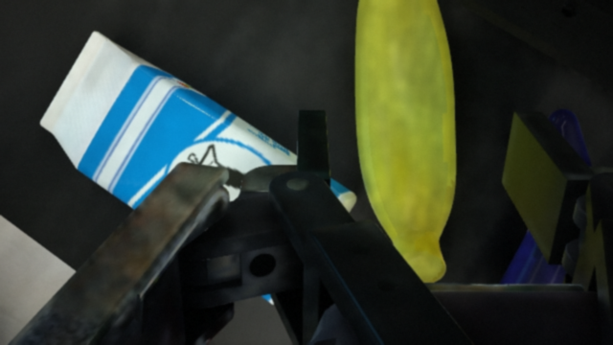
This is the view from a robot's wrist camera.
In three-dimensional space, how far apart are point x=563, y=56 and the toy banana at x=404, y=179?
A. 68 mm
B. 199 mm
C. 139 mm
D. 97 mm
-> A.
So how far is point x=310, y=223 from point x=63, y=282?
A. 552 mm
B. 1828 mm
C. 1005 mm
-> C.
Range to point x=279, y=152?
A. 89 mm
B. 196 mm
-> B.
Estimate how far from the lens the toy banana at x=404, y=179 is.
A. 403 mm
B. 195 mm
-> B.
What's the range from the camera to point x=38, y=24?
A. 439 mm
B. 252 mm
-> B.
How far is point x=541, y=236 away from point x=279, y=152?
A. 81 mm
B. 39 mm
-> A.
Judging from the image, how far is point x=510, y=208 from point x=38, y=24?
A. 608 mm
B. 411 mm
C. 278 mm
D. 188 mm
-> D.
